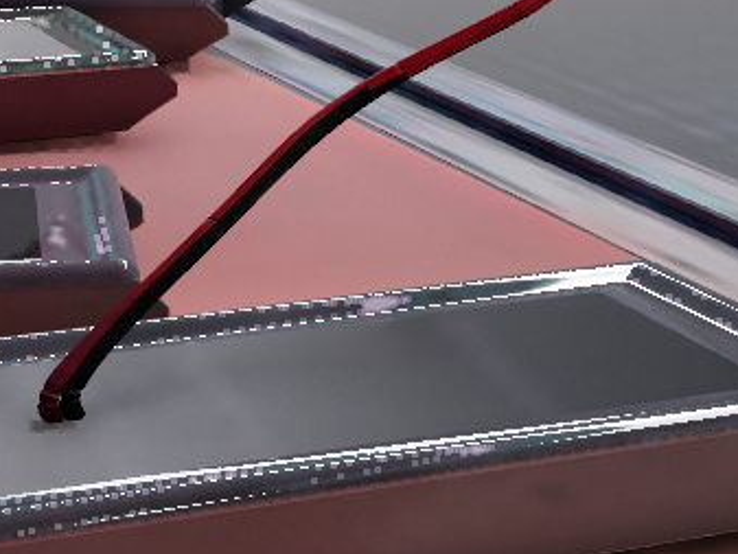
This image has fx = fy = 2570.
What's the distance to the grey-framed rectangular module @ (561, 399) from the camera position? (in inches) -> Close to 10.6 inches.
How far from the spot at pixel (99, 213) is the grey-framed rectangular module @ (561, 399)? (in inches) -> roughly 3.9 inches
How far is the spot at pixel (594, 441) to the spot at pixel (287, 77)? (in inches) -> I'd say 10.9 inches.
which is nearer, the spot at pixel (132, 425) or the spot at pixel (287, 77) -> Looks like the spot at pixel (132, 425).
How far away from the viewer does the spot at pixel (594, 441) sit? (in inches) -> Roughly 10.1 inches from the viewpoint.
